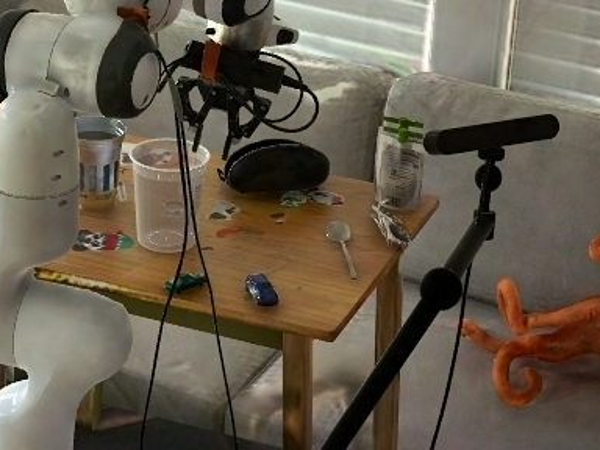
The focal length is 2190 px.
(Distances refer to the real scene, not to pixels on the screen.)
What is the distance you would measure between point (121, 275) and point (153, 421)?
0.74 m

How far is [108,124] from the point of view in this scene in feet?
10.82

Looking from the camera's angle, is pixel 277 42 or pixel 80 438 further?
pixel 80 438

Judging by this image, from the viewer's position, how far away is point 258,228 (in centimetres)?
325.8

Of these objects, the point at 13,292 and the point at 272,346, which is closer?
the point at 13,292

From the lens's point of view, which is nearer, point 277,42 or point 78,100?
point 78,100

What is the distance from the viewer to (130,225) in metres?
3.24

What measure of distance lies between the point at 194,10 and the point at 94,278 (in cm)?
42.1

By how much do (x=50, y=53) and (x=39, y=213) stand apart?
18.7 cm

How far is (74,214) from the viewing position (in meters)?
2.59

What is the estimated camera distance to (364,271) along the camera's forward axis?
3.15 m

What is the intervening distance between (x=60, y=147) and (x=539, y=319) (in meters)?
1.54

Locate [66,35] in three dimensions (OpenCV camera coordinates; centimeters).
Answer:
(-27.4, -22.3, 256.2)

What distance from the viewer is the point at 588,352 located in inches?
151.36

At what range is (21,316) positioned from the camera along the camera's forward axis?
261.7 centimetres

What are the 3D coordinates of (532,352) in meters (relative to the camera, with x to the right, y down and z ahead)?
(0.412, 0.226, 3.887)

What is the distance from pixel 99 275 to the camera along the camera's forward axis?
3088mm

